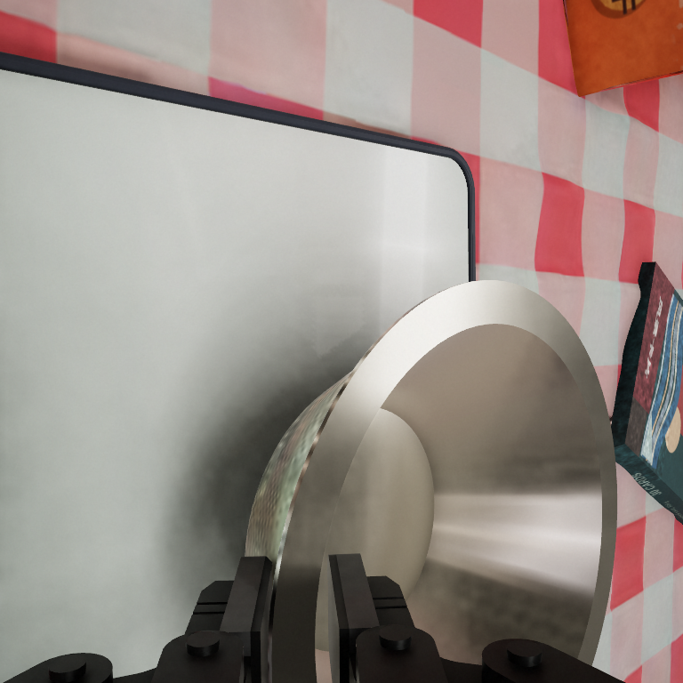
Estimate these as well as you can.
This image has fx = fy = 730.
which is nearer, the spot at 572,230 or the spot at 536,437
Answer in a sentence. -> Out of the spot at 572,230 and the spot at 536,437, closest to the camera is the spot at 536,437.
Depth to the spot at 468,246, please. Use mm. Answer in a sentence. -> The spot at 468,246 is at a depth of 265 millimetres.
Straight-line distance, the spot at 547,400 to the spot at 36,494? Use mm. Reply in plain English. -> Straight-line distance, the spot at 547,400 to the spot at 36,494: 135 millimetres.
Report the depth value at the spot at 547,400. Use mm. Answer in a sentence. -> The distance from the camera to the spot at 547,400 is 207 millimetres.
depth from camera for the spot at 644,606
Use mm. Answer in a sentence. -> Looking through the camera, the spot at 644,606 is about 397 millimetres away.
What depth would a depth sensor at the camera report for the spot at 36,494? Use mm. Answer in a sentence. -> In camera coordinates, the spot at 36,494 has a depth of 157 millimetres.
